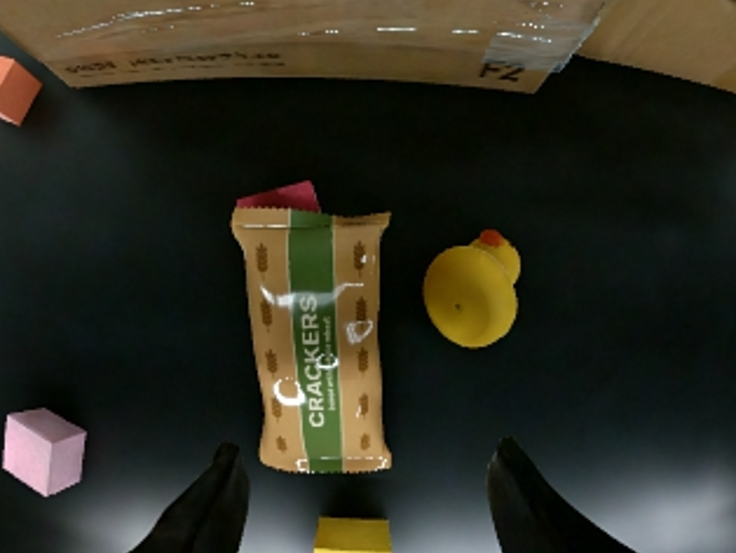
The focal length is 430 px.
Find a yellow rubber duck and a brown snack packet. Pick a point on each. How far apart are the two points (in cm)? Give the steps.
Yellow rubber duck: at (458, 308), depth ≈ 18.4 cm
Brown snack packet: at (312, 383), depth ≈ 17.2 cm
Difference across the image ≈ 6.9 cm
Depth difference = 18.4 − 17.2 = 1.2 cm
Distance = √(difference across the image² + depth difference²) = √(6.9² + 1.2²) = 7.0 cm
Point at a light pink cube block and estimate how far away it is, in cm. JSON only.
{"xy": [33, 451], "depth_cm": 15.9}
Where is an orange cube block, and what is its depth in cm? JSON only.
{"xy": [1, 87], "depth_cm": 20.7}
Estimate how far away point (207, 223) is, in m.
0.219
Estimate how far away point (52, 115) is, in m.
0.237
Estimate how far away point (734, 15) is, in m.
0.156
